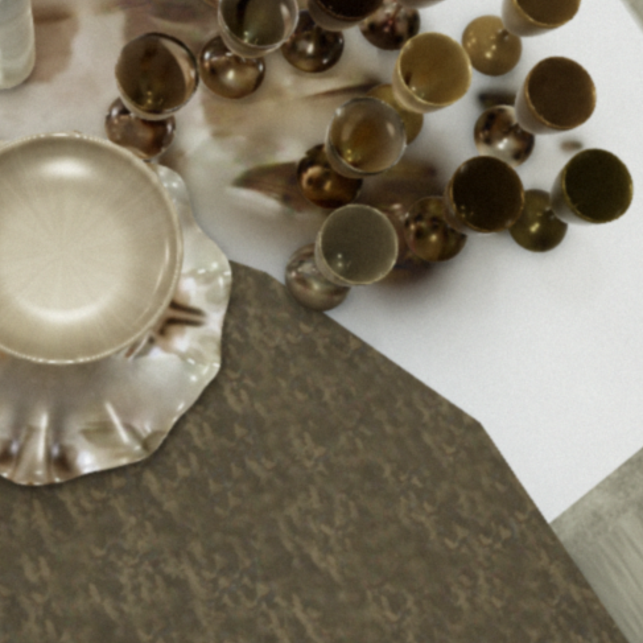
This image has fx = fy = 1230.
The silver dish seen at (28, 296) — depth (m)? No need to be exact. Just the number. 1.1
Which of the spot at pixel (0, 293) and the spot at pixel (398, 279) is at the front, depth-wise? spot at pixel (0, 293)
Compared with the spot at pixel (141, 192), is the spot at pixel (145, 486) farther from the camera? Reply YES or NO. YES
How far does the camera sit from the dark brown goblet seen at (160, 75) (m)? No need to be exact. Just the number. 1.4
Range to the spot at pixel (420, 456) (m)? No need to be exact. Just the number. 1.5
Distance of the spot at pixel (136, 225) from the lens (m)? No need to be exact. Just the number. 1.2
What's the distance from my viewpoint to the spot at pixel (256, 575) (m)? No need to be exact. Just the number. 1.4
